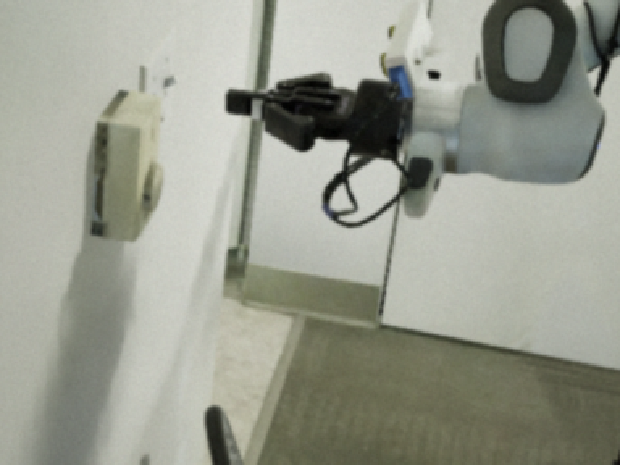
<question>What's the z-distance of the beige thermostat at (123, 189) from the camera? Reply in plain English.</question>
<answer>I'd estimate 1.35 m.</answer>
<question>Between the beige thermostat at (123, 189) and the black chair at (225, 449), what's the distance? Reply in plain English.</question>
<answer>roughly 0.51 m</answer>
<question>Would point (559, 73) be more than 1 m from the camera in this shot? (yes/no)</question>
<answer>yes</answer>
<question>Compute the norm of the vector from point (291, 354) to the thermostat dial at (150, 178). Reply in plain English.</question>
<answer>roughly 1.99 m</answer>
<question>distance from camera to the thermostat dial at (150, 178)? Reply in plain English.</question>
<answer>Somewhere near 1.36 m.</answer>
